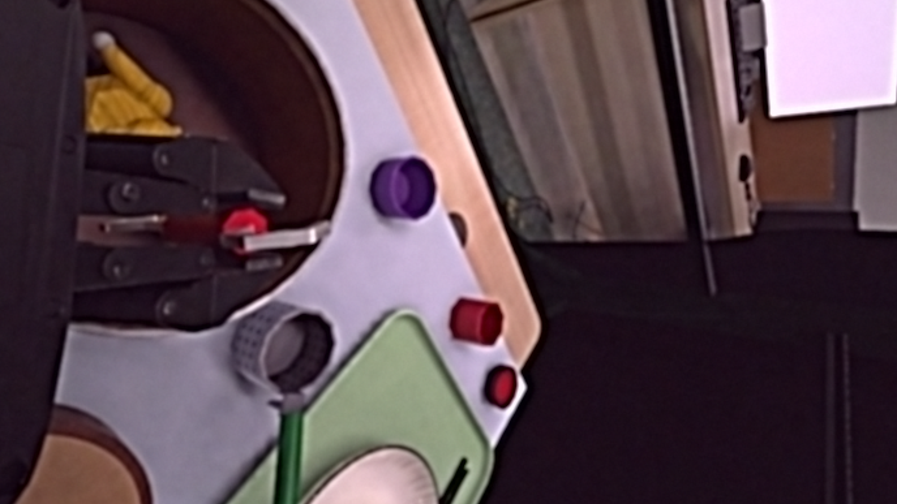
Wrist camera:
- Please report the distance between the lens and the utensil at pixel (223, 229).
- Around 5.5 inches.
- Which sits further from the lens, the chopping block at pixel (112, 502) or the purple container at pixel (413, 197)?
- The purple container.
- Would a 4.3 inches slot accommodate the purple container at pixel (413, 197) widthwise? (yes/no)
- Yes
